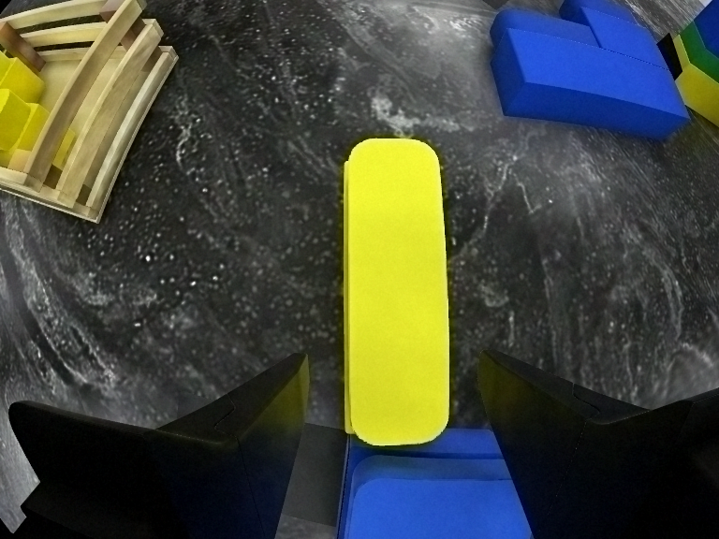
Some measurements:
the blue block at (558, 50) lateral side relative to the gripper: right
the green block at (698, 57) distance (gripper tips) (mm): 279
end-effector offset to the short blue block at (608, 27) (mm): right: 145, up: 162, forward: 96
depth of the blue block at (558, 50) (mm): 151
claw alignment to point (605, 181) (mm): right: 128, up: 60
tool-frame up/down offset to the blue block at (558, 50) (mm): up: 129
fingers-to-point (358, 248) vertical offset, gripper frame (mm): up: 35
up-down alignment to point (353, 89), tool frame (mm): up: 102
